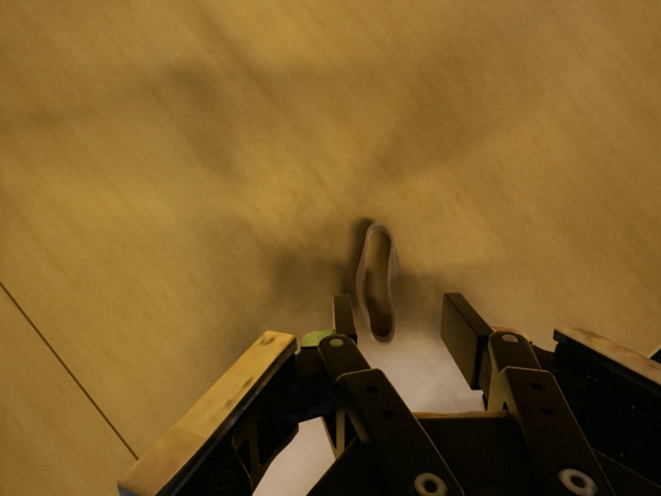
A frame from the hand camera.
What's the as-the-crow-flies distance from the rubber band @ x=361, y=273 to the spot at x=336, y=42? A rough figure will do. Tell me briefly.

Approximately 0.11 m.

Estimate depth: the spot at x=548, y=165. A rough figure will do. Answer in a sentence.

It's roughly 0.19 m from the lens.

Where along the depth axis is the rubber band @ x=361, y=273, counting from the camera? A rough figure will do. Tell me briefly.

About 0.17 m from the camera.

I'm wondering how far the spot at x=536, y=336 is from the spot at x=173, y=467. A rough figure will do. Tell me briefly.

Roughly 0.17 m.

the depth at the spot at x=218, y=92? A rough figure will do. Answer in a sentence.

Its depth is about 0.19 m.

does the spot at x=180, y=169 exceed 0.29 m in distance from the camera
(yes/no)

No

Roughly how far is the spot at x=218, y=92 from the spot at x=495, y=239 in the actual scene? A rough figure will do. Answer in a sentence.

It comes to 0.15 m.

